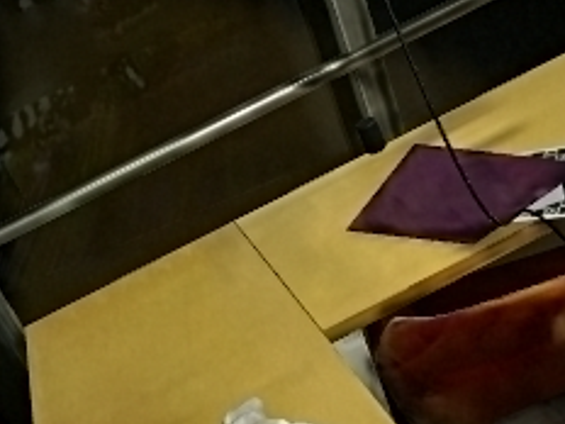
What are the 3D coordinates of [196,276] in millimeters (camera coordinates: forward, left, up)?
(1403, 157, -117)

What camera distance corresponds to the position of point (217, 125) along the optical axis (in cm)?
151.5

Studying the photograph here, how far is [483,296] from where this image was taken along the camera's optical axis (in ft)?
5.366

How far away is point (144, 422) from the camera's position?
1.086 meters

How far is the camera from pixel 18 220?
1454mm

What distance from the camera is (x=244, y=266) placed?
1372 millimetres

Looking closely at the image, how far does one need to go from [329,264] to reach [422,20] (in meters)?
0.572

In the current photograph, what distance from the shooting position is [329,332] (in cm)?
113.9

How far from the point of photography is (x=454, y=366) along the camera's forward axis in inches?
42.20

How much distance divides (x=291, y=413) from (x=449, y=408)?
26.1cm

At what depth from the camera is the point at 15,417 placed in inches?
65.53

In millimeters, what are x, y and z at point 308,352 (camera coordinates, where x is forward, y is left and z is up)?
(1103, -35, -198)

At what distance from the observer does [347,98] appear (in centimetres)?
170.8

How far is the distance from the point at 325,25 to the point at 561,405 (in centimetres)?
98.0

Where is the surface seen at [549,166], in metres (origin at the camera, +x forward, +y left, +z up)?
(1.295, -0.413, 0.067)
